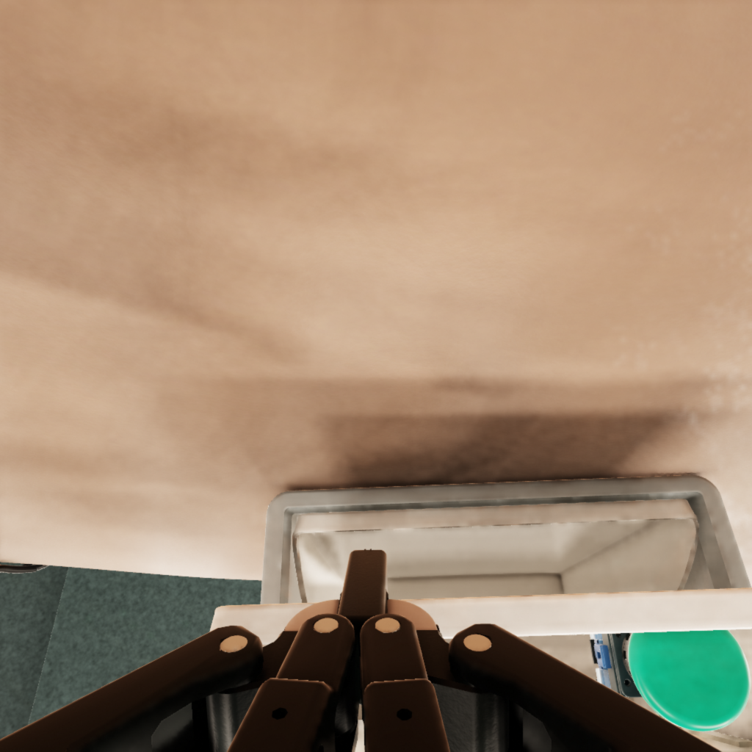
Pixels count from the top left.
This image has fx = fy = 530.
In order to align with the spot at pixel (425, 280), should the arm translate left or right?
right
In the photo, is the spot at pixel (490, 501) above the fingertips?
yep
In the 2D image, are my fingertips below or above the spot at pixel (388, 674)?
above
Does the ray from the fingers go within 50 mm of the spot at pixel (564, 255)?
nope
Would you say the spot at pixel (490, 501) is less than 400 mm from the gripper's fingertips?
yep
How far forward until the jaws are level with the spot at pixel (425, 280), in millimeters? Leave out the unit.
13
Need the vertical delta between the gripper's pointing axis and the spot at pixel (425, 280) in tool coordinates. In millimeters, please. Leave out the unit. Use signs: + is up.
89
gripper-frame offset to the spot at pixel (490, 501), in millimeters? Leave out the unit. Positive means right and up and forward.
(68, -40, 180)
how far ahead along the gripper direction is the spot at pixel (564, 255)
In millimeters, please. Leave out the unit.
5
